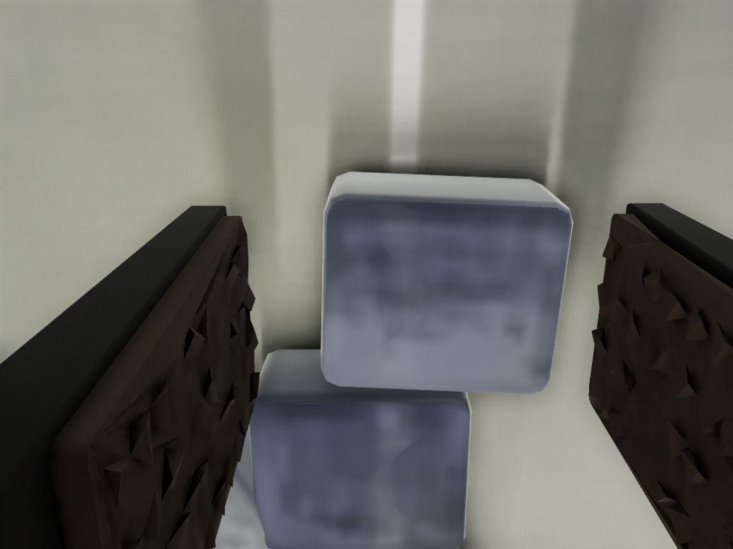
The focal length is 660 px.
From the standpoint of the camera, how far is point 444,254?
8.4 centimetres

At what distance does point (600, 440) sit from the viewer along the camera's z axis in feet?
0.370

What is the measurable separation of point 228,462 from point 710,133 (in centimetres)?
8.0

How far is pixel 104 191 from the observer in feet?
0.327

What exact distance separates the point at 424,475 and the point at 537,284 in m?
0.033

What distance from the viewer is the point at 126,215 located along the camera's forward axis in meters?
0.101

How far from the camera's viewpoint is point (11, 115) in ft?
0.315

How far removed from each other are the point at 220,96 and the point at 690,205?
0.071 metres

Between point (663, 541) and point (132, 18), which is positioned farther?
point (663, 541)

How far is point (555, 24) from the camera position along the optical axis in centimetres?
9.1

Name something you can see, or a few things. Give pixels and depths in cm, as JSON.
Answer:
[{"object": "blue-grey block", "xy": [497, 294], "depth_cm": 8.6}]

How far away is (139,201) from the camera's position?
10.0cm

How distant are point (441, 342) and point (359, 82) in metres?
0.039

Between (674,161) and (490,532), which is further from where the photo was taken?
(490,532)

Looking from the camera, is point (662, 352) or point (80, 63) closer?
point (662, 352)

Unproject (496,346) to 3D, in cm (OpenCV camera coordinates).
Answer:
(1.7, 1.0, 8.8)

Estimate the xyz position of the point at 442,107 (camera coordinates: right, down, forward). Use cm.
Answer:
(1.1, -2.4, 9.5)

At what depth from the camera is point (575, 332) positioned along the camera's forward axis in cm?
10.6
